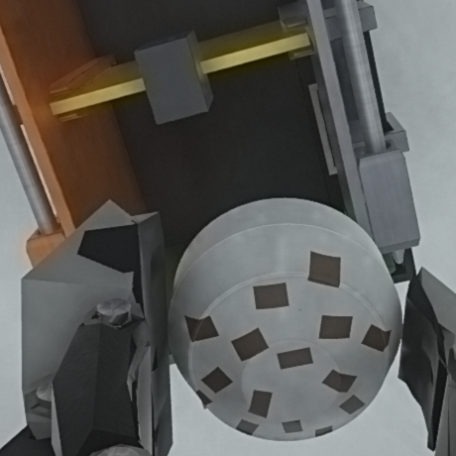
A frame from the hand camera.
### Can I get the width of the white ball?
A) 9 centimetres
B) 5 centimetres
B

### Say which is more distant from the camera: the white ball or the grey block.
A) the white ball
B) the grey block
B

